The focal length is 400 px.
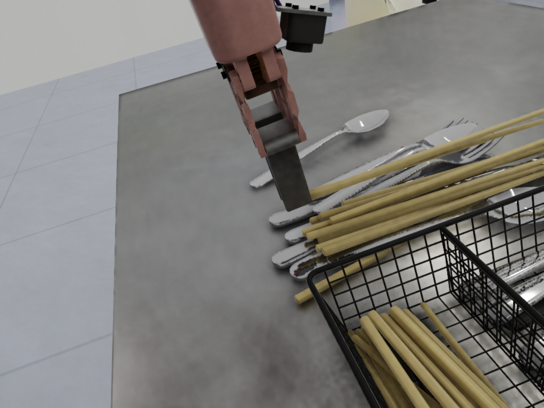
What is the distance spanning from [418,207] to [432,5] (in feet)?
2.303

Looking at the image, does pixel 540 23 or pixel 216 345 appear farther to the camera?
pixel 540 23

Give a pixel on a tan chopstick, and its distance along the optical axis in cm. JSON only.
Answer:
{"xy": [399, 317], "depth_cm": 25.1}

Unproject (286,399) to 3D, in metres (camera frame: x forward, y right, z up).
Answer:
(0.241, 0.009, -0.116)

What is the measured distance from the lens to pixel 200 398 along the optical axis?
251mm

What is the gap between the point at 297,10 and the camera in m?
0.235

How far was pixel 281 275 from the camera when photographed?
32.1cm

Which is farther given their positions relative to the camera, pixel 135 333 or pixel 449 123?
pixel 449 123

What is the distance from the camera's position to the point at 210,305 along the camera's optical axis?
310mm

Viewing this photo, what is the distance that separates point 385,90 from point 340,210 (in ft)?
0.958

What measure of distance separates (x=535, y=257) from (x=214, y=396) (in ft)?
0.748

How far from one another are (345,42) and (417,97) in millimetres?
299

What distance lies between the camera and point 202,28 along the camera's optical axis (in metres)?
0.215

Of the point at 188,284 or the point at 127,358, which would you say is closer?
the point at 127,358

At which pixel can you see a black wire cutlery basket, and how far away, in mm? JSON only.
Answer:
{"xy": [371, 393], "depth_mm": 181}

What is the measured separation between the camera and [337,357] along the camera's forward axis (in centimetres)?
25.6

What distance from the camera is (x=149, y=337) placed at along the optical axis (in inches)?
11.69

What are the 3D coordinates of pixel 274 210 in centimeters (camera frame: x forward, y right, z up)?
(39.1, 0.3, -0.6)

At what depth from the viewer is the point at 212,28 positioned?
20.8 centimetres
